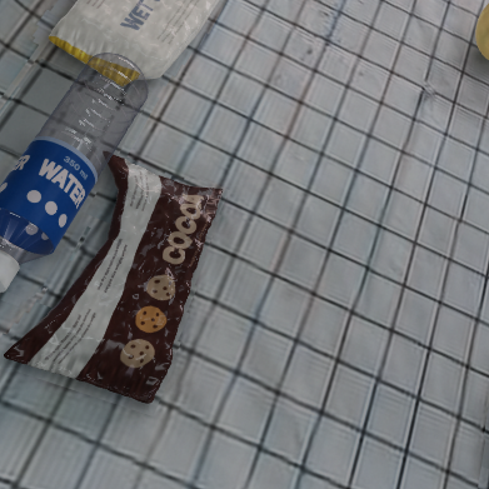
Estimate the clear plastic bottle near column 115, row 83's real width, not how big it looks in the image. Report lengths in m. 0.06
How far back from the lens is the clear plastic bottle near column 115, row 83? Report lengths in m. 0.55
